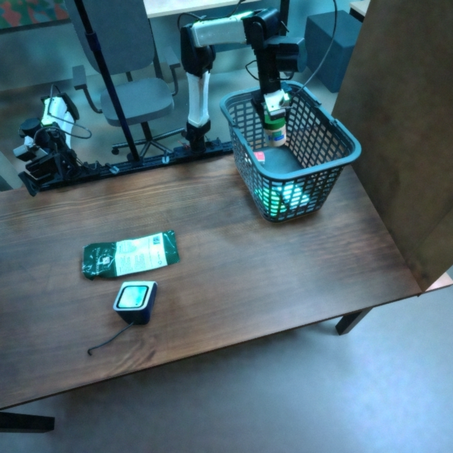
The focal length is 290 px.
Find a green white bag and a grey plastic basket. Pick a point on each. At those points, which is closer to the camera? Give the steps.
Green white bag: at (102, 262), depth: about 89.9 cm
Grey plastic basket: at (282, 166), depth: about 111.9 cm
Comparison: 89.9 < 111.9
Closer to the camera: green white bag
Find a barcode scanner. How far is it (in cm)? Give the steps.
Location: (144, 292)
Edge pixels: (116, 296), (153, 305)
Size in the image = sqrt((153 - 116)^2 + (305 - 296)^2) = 38 px
Physical size: about 10.2 cm
Depth = focal length * physical size / size in the image = 290 * 10.2 / 38 = 77.8 cm
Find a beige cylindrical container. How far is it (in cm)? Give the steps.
Location: (273, 140)
Edge pixels: (264, 138), (285, 134)
Size in the image = sqrt((285 - 264)^2 + (138 - 134)^2) = 21 px
Physical size: about 6.5 cm
Depth = focal length * physical size / size in the image = 290 * 6.5 / 21 = 89.8 cm
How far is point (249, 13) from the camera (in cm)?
70.2
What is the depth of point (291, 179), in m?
0.743
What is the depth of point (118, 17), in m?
1.837
